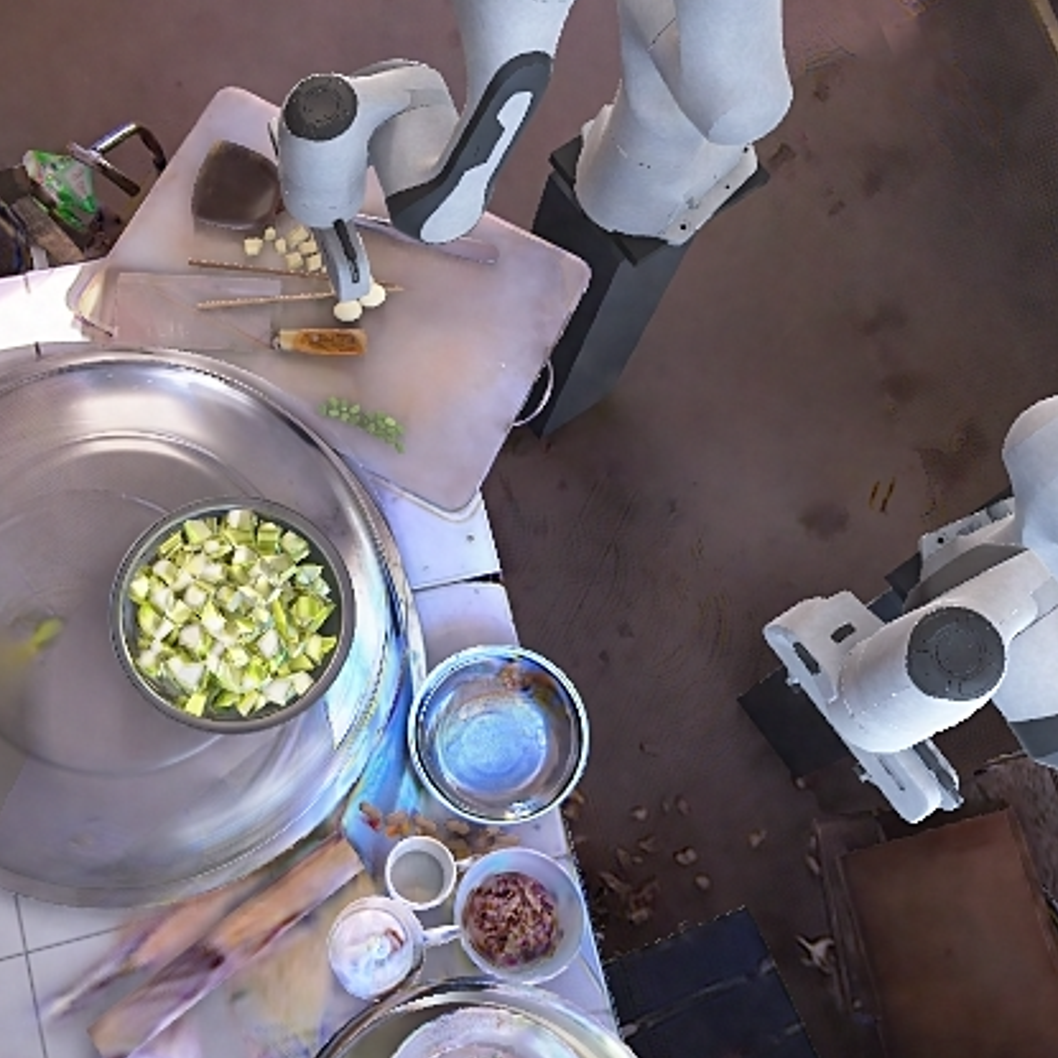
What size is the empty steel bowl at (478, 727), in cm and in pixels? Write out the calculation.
Real span ≈ 18.4 cm
Opposite edges: (498, 644), (498, 826)
Span in pixels = 826 - 644 = 182 px
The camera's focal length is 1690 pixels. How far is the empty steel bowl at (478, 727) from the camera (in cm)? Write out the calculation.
Distance = focal length * real span / span in pixels = 1690 * 18.4 / 182 = 170.9 cm
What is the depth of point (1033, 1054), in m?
1.982
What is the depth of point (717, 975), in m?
2.026
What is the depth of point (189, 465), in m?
1.798
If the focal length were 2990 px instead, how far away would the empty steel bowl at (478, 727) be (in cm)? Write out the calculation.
Distance = focal length * real span / span in pixels = 2990 * 18.4 / 182 = 302.3 cm
